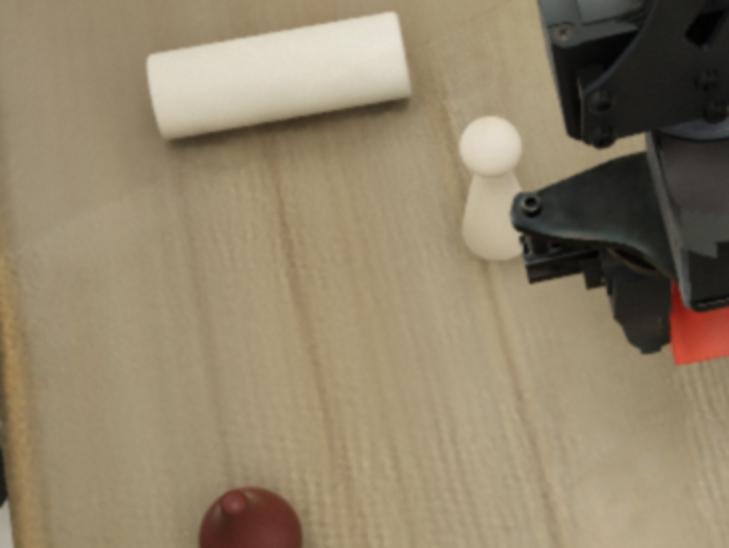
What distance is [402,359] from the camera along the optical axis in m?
0.59

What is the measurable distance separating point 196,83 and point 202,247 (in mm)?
57

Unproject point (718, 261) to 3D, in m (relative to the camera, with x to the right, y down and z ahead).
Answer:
(0.081, -0.003, 0.395)

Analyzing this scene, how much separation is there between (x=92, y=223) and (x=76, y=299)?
3.1 cm

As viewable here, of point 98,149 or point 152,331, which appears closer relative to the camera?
point 152,331

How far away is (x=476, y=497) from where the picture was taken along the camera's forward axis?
0.56 m

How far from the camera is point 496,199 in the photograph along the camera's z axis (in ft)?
1.89

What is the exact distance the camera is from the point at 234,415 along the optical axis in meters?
0.58

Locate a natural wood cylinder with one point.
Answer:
[300,69]

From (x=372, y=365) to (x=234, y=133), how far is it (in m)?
0.11

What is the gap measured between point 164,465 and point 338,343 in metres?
0.07

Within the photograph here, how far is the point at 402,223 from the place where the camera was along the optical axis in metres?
0.61

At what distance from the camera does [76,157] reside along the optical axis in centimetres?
64.3

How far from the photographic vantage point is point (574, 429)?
565 millimetres

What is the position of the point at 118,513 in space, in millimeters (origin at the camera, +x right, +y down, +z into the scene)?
(-79, 77, 570)

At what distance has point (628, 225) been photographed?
423 mm
